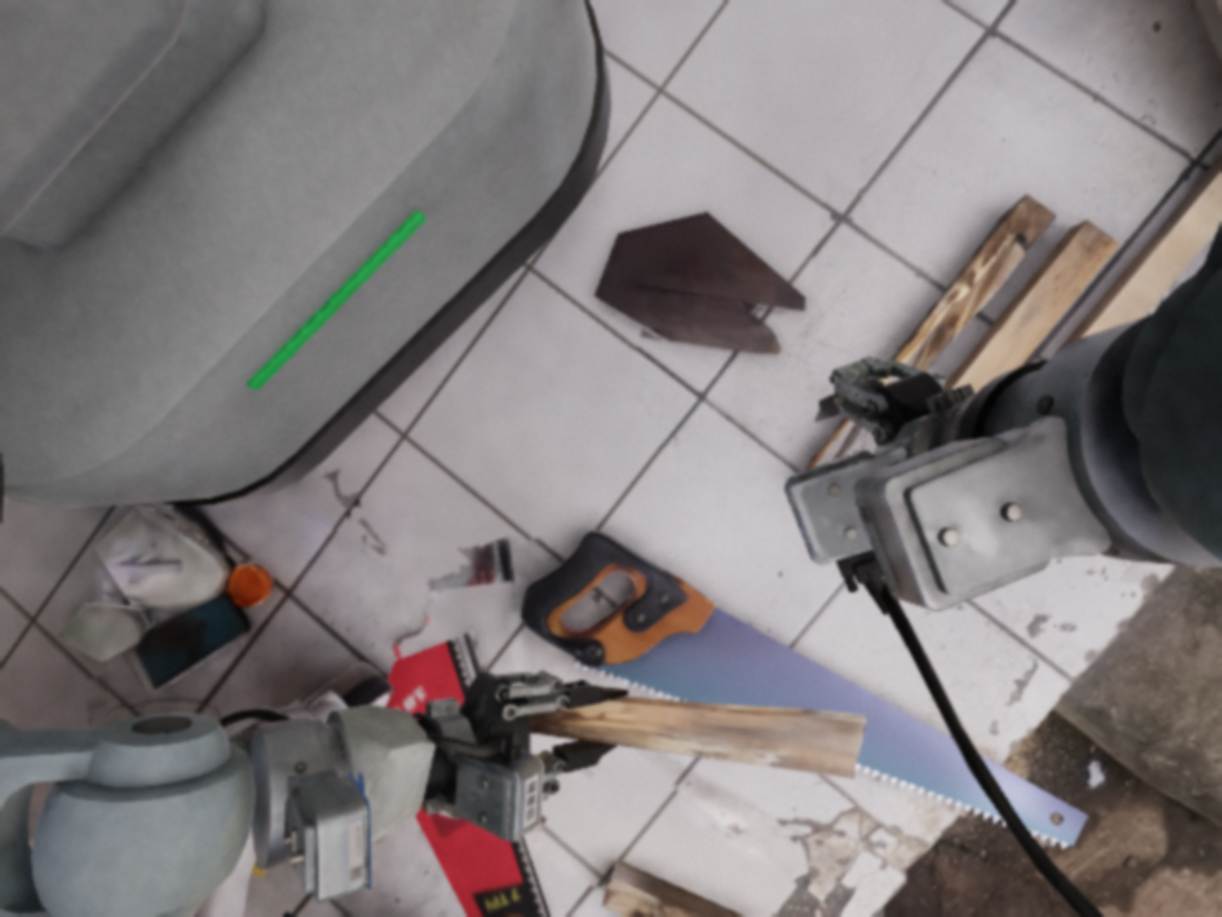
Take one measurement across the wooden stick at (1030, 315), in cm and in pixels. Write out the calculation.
Physical size ≈ 3.9 cm
Edge pixels: (1012, 300), (1049, 331)
Size in pixels = √((1049 - 1012)² + (331 - 300)²) = 48 px
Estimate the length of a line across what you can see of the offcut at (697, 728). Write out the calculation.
Physical size ≈ 3.7 cm
Edge pixels: (693, 756), (701, 703)
Size in pixels = √((701 - 693)² + (756 - 703)²) = 54 px
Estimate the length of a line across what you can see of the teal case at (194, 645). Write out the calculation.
Physical size ≈ 5.4 cm
Edge pixels: (175, 615), (206, 662)
Size in pixels = √((206 - 175)² + (662 - 615)²) = 56 px
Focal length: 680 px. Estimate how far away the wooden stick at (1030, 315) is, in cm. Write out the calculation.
Depth = focal length × physical size / size in pixels = 680 × 3.9 / 48 = 55.2 cm
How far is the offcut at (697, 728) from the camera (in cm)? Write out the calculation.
Depth = focal length × physical size / size in pixels = 680 × 3.7 / 54 = 46.6 cm
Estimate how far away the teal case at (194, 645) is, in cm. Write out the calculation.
Depth = focal length × physical size / size in pixels = 680 × 5.4 / 56 = 65.6 cm
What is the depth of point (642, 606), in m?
0.601
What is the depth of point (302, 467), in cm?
59.4
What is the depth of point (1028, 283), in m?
0.575
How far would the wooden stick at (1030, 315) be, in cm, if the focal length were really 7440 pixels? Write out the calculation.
Depth = focal length × physical size / size in pixels = 7440 × 3.9 / 48 = 604.5 cm
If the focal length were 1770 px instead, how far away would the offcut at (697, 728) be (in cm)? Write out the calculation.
Depth = focal length × physical size / size in pixels = 1770 × 3.7 / 54 = 121.3 cm
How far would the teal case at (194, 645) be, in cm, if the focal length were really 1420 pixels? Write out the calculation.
Depth = focal length × physical size / size in pixels = 1420 × 5.4 / 56 = 136.9 cm
